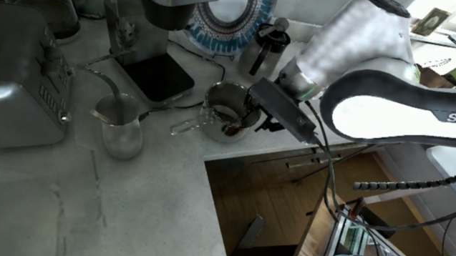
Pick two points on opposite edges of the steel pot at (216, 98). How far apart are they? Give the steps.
Real span ≈ 15.0 cm
Edge pixels: (202, 104), (238, 139)
Span in pixels = √((238 - 202)² + (139 - 104)²) = 50 px
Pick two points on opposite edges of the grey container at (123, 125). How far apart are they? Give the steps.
Real span ≈ 7.9 cm
Edge pixels: (103, 132), (138, 121)
Span in pixels = √((138 - 103)² + (132 - 121)²) = 37 px
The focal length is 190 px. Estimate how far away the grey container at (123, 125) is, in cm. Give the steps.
Distance = focal length × real span / span in pixels = 190 × 7.9 / 37 = 40.6 cm
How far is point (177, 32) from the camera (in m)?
0.829
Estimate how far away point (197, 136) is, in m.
0.581
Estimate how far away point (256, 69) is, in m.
0.698
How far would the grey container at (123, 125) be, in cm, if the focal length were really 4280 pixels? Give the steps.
Distance = focal length × real span / span in pixels = 4280 × 7.9 / 37 = 913.8 cm
